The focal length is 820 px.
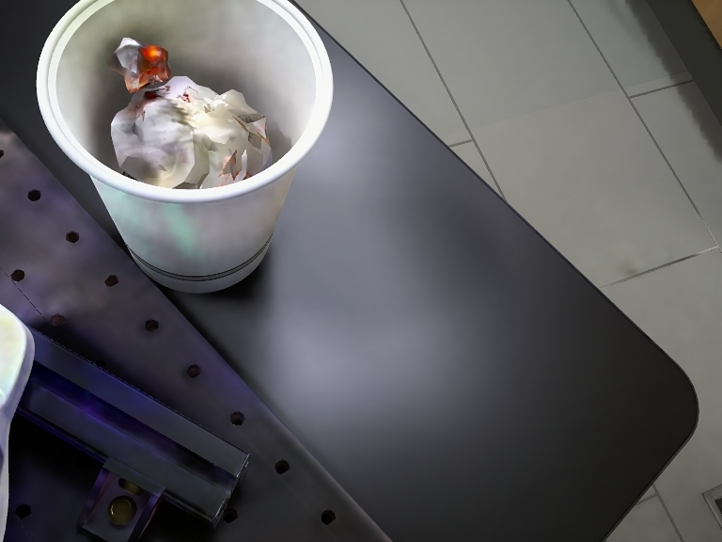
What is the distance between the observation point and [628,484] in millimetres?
341

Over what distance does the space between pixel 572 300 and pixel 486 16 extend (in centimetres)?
118.8

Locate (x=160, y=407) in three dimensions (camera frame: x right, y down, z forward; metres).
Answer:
(-0.070, 0.048, 0.287)

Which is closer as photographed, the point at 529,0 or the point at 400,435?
the point at 400,435

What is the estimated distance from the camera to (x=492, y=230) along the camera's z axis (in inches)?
15.00

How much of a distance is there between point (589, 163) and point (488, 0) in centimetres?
36.3

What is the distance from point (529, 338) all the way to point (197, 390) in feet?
0.479

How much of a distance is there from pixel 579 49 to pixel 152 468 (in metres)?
1.354

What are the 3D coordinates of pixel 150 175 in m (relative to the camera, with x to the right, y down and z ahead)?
(-0.073, -0.033, 0.285)

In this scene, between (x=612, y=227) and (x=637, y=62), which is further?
(x=637, y=62)

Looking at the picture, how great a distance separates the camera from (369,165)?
0.385m

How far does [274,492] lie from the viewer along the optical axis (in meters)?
0.305

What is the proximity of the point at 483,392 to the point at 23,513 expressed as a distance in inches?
7.32

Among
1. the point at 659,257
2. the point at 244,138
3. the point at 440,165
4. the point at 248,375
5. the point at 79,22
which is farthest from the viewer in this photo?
the point at 659,257

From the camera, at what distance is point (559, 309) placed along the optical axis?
37.0 centimetres

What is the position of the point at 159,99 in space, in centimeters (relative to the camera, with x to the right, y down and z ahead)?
(-7.2, -6.1, 29.0)

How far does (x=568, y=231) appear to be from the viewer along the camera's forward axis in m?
1.294

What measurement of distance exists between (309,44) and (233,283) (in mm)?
115

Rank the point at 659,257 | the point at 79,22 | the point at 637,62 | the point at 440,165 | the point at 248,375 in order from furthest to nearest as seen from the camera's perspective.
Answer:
1. the point at 637,62
2. the point at 659,257
3. the point at 440,165
4. the point at 248,375
5. the point at 79,22

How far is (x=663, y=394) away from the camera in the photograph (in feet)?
1.183

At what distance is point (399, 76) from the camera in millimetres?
1366

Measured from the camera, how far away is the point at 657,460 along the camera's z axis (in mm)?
348

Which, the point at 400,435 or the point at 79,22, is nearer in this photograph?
the point at 79,22
